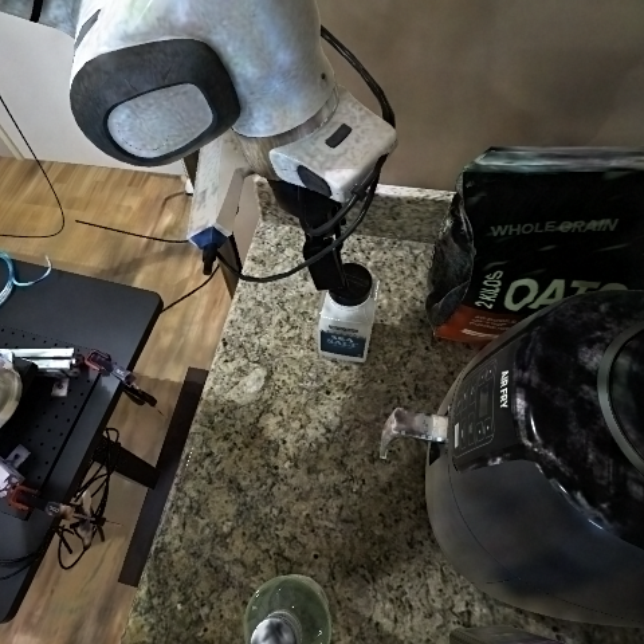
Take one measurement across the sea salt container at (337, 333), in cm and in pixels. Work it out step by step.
Actual size ≈ 7.1 cm
Opposite edges: (318, 311), (372, 321)
Size in the image = √((372 − 318)² + (321 − 311)²) = 55 px
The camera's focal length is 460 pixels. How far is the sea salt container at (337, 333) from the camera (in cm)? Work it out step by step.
Depth = focal length × actual size ÷ size in the image = 460 × 7.1 ÷ 55 = 59.4 cm
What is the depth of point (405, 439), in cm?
64.1
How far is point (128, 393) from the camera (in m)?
0.976
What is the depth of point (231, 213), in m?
0.392
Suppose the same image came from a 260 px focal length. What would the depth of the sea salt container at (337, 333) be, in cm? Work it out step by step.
Depth = focal length × actual size ÷ size in the image = 260 × 7.1 ÷ 55 = 33.6 cm
